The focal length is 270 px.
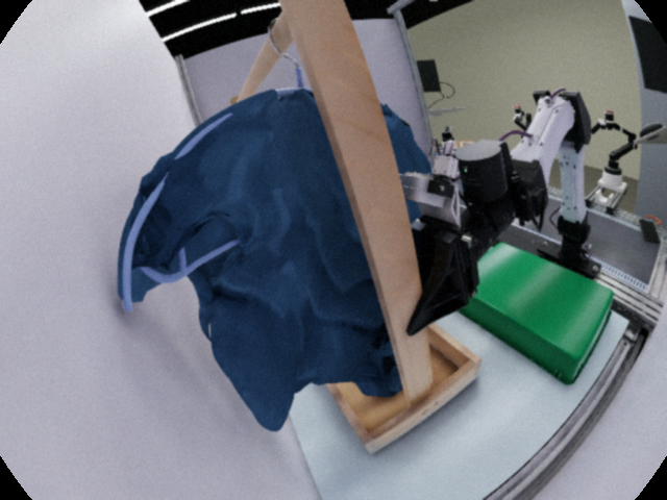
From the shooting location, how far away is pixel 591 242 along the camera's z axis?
566 millimetres

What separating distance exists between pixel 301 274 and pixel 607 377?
606 millimetres

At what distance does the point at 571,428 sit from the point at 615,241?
64.7 centimetres

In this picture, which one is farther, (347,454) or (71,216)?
(347,454)

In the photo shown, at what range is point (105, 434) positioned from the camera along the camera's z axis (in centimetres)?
7.0

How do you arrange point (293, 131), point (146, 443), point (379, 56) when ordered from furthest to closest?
point (379, 56), point (293, 131), point (146, 443)

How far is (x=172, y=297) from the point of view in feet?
0.747

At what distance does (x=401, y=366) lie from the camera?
0.313 m

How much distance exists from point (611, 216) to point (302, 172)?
113.3 centimetres

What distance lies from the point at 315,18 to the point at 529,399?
58.0cm

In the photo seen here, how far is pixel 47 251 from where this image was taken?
79 mm

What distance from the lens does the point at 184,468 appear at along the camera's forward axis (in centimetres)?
10.8

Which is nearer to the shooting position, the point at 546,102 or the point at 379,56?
the point at 546,102

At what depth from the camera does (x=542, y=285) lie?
0.455m

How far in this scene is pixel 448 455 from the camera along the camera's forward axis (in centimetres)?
30.6

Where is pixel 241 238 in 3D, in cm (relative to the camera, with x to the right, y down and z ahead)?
(-7.1, -0.9, 19.8)

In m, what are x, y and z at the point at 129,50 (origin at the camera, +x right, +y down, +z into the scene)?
(-0.318, -0.312, 0.252)
